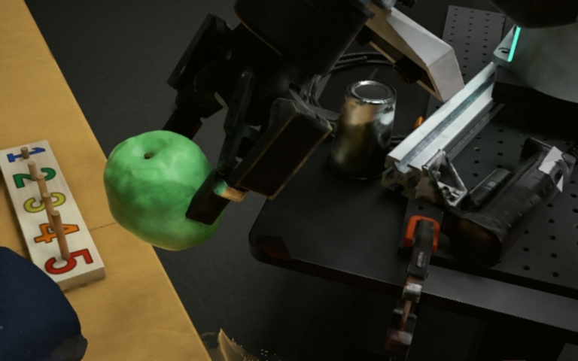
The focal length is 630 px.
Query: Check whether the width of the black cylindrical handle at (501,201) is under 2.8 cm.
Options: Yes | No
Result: No
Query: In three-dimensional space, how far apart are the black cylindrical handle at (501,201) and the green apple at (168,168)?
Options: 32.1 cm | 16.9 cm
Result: 32.1 cm
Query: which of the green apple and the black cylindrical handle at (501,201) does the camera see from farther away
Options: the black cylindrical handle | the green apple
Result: the black cylindrical handle
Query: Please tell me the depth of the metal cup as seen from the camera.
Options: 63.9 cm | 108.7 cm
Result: 63.9 cm
